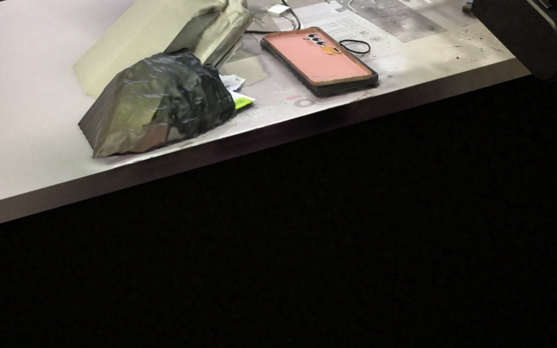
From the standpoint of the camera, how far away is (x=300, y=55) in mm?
2796

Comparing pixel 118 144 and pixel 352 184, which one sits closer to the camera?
pixel 118 144

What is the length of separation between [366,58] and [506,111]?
19.3 cm

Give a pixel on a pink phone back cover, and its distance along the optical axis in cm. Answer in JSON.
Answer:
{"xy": [325, 68], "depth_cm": 275.7}

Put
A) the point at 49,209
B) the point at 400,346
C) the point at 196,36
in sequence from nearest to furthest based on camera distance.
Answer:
the point at 49,209 → the point at 196,36 → the point at 400,346

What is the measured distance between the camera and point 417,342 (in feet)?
9.62

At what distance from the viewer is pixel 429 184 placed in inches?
111.70

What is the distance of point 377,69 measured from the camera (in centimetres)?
278.5

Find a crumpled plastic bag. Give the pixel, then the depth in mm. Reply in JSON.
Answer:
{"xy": [130, 113], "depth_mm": 2624}

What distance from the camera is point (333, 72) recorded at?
2.75m

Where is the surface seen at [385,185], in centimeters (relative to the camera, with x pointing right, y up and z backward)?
(13.3, -1.4, -280.1)

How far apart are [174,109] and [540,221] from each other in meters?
0.58

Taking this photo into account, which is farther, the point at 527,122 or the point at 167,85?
the point at 527,122

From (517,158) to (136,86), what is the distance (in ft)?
1.76

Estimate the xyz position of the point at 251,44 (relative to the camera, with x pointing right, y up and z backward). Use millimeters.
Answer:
(-35, 163, -2861)

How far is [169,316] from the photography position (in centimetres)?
271.0

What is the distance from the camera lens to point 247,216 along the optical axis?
8.891 feet

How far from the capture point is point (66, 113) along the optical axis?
2.70 metres

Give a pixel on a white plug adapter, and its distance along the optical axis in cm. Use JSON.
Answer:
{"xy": [277, 8], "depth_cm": 294.6}

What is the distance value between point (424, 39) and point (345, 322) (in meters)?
0.37
